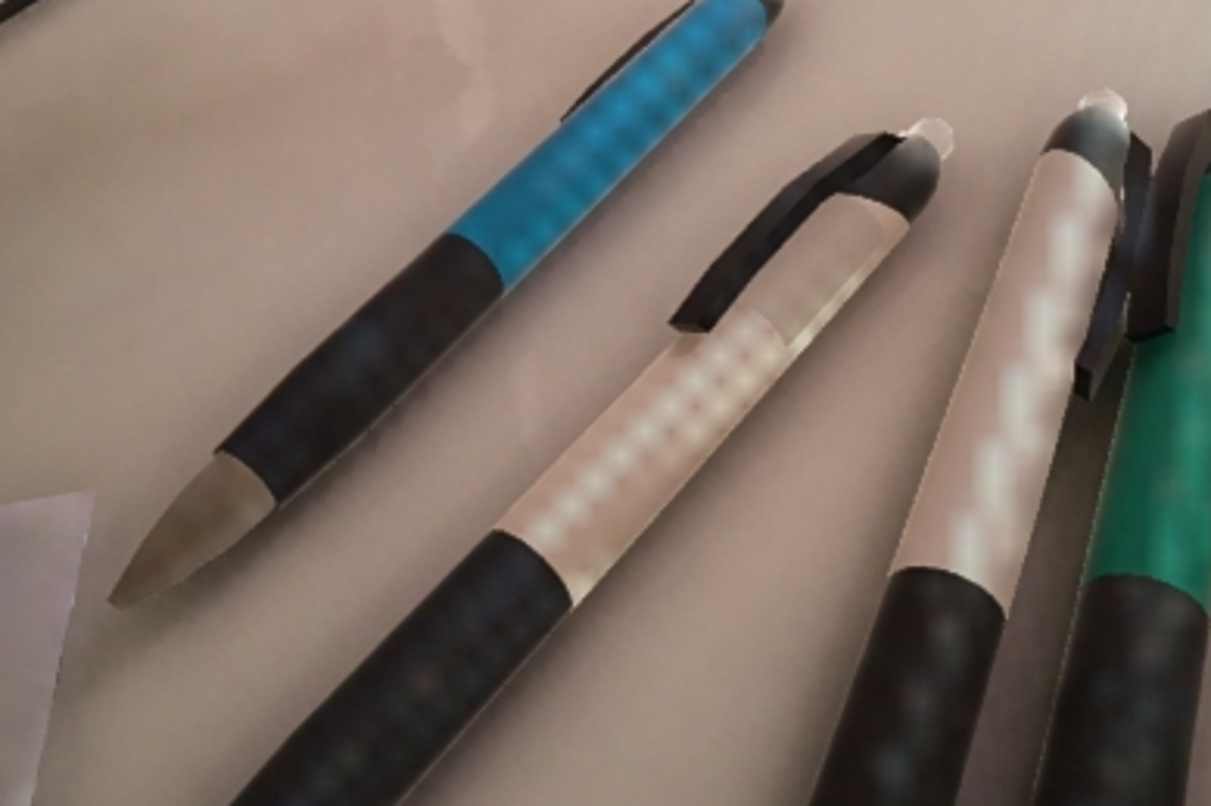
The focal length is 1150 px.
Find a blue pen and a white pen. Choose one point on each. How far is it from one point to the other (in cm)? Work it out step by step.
Blue pen: pixel (331, 409), depth ~ 12.3 cm
White pen: pixel (832, 247), depth ~ 13.3 cm
Difference across the image ~ 5.8 cm
Depth difference = 13.3 - 12.3 = 1.0 cm
Distance = sqrt(difference across the image**2 + depth difference**2) = sqrt(5.8**2 + 1.0**2) = 5.9 cm
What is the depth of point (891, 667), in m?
0.095
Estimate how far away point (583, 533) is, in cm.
10.8
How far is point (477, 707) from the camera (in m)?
0.101
